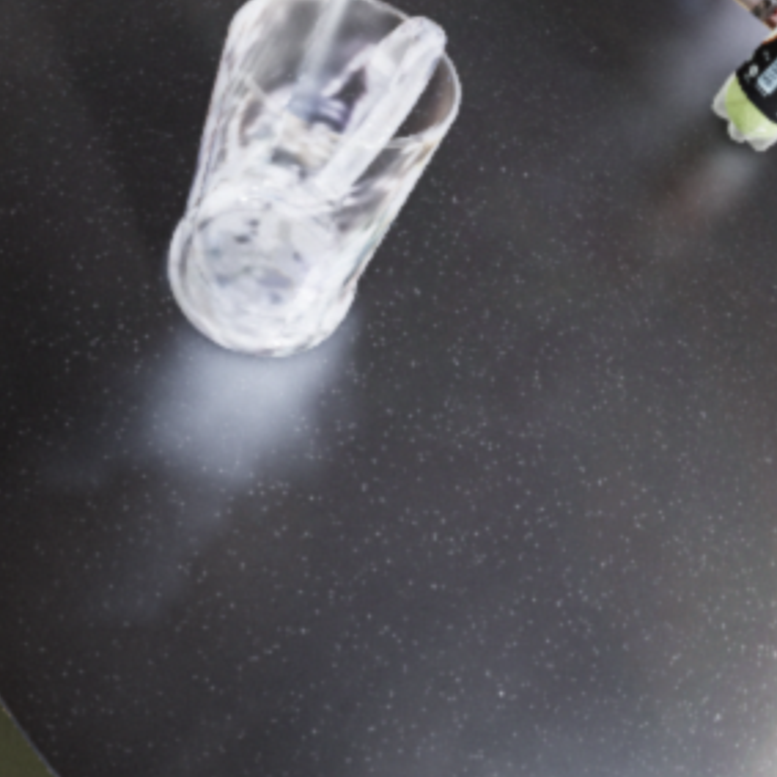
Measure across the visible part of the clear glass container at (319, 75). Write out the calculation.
True span ≈ 7.9 cm
Edges: (200, 145), (404, 200)
Span in the image = √((404 - 200)² + (200 - 145)²) = 211 px
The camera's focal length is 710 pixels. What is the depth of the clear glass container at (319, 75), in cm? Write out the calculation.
Distance = focal length × true span / span in the image = 710 × 7.9 / 211 = 26.6 cm
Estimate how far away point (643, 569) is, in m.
0.351
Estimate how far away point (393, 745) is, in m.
0.270
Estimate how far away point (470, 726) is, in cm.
28.4
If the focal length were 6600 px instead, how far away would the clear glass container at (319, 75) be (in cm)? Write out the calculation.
Distance = focal length × true span / span in the image = 6600 × 7.9 / 211 = 247.1 cm
